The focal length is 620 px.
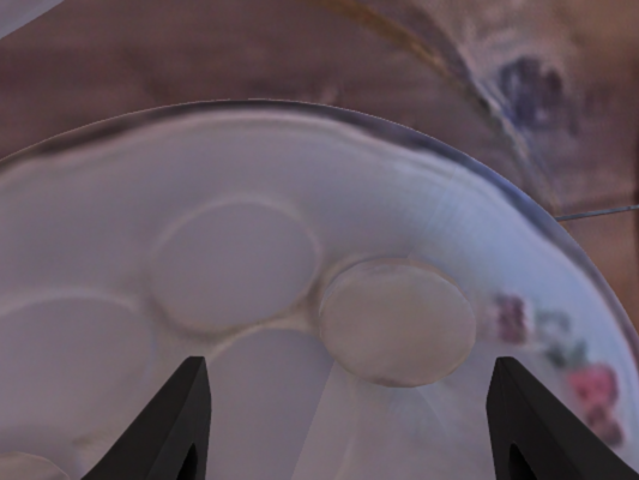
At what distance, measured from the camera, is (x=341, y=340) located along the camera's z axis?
0.16 meters

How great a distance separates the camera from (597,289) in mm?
164

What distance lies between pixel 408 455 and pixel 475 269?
0.195 feet

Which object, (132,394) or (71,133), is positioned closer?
(71,133)

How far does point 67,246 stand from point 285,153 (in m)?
0.05

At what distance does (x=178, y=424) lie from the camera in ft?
0.30

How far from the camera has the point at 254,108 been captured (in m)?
0.14

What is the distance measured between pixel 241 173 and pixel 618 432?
12.3 centimetres

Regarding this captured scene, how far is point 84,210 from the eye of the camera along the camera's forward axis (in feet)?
0.41

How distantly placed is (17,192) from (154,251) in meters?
0.03

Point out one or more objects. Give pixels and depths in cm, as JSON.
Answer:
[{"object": "slice", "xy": [407, 321], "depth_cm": 15.9}]

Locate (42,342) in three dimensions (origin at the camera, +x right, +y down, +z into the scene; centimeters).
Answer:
(-5.9, 2.2, 13.2)

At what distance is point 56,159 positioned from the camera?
122mm

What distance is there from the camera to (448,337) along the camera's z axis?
0.530ft

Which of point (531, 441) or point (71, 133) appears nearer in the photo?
point (531, 441)

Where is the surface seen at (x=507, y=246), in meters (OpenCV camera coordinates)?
(0.048, 0.002, 0.158)

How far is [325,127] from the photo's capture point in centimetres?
14.1

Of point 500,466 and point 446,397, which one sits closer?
point 500,466
